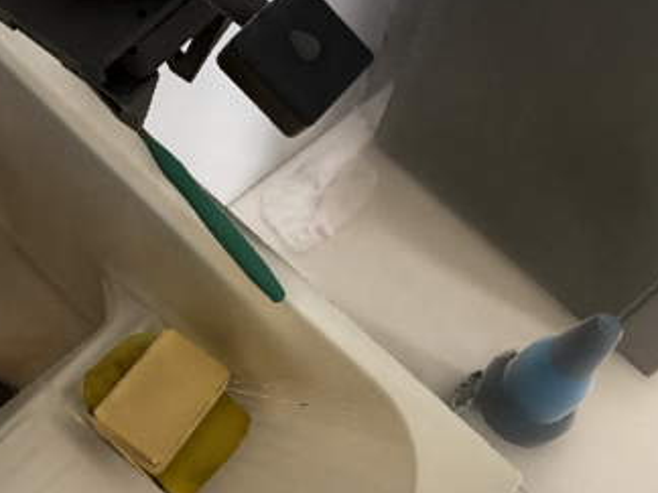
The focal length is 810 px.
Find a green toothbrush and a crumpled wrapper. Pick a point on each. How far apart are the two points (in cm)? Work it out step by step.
Green toothbrush: at (163, 157), depth ≈ 44.7 cm
Crumpled wrapper: at (323, 205), depth ≈ 148.7 cm
Offset across the image ≈ 16.0 cm
Depth offset = 148.7 − 44.7 = 104.0 cm
Total distance = √(offset across the image² + depth offset²) = √(16.0² + 104.0²) = 105.2 cm
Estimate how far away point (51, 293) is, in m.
0.670
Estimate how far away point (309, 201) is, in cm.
149.6
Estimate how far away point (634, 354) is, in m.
1.397
